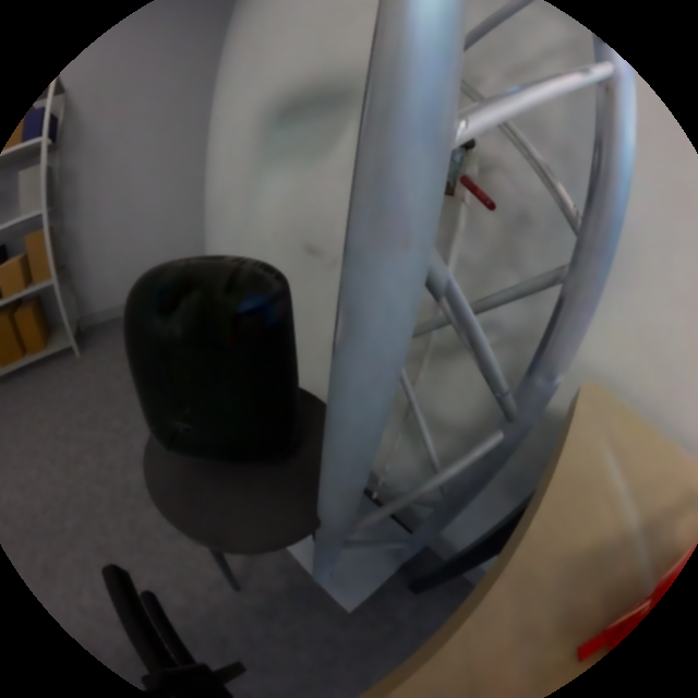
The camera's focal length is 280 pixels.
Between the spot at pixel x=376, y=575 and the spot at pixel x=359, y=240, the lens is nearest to the spot at pixel x=359, y=240.
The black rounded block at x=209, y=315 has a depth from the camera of 19.1 centimetres.
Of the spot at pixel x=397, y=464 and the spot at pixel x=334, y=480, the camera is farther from the spot at pixel x=397, y=464.
